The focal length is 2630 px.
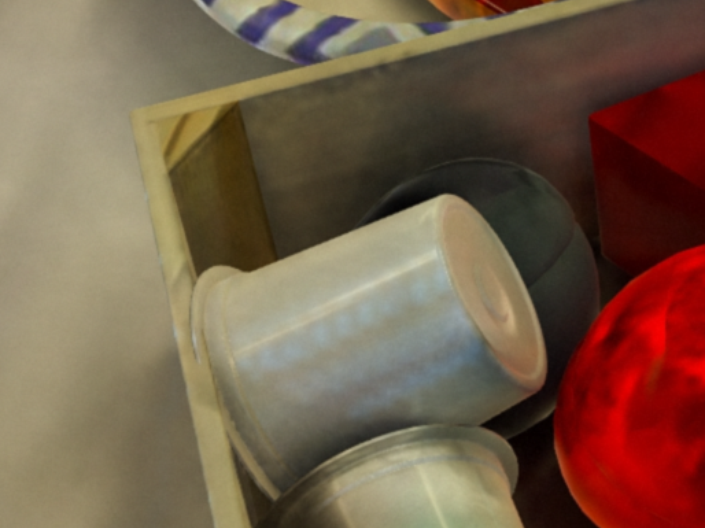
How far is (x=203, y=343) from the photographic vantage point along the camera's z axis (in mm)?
441

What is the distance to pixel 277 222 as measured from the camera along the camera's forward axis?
506 millimetres

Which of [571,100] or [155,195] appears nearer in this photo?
[155,195]

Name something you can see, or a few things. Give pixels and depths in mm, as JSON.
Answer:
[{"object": "white cup-shaped container", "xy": [413, 339], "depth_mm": 430}]

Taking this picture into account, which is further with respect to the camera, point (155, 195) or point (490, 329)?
point (155, 195)

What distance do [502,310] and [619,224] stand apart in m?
0.072

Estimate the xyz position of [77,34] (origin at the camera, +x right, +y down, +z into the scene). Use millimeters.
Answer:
(-63, -52, 600)

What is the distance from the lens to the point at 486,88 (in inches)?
19.40

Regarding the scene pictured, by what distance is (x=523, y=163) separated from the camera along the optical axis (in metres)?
0.509

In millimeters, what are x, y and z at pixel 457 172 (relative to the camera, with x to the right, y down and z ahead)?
(19, -17, 483)

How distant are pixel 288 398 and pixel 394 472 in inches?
0.84

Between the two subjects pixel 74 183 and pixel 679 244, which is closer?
pixel 679 244

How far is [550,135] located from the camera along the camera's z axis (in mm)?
505

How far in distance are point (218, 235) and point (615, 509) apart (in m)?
0.096

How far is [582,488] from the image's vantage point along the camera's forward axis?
451 mm

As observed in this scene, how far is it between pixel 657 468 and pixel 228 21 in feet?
0.513

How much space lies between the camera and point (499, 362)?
43.1cm

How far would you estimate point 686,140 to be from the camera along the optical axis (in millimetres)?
487
